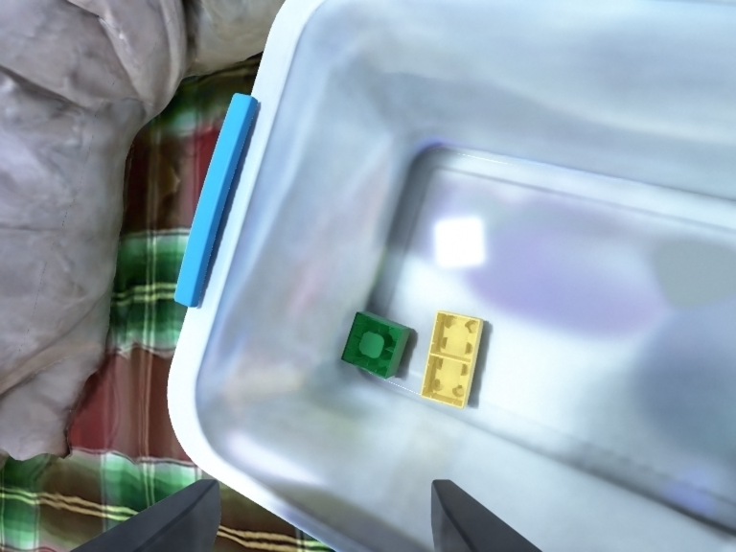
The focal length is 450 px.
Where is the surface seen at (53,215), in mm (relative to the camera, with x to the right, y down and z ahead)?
(-183, -35, 263)

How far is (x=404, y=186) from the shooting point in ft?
0.856

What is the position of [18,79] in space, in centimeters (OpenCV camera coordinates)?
(-17.7, -10.0, 22.9)

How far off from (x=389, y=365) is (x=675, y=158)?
156 millimetres

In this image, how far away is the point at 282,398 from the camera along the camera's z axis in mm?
194

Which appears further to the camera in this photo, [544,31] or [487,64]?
[487,64]

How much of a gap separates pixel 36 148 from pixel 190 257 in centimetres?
16.4

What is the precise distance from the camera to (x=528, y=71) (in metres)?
0.159

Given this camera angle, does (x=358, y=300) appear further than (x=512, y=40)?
Yes

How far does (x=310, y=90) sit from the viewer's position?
0.161 meters

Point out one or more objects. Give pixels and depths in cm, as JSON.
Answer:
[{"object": "green square block", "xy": [372, 348], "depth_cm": 24.0}, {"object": "yellow block", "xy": [456, 345], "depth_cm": 23.5}]

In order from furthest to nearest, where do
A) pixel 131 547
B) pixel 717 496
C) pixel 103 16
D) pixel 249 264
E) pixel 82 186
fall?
pixel 82 186
pixel 103 16
pixel 717 496
pixel 249 264
pixel 131 547

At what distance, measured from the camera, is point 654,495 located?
0.685ft

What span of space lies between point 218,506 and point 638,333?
7.83 inches

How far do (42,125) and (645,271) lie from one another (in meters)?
0.318

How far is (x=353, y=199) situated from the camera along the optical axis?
0.213m

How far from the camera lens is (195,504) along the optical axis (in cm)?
8.6

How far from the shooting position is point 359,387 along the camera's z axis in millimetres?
244
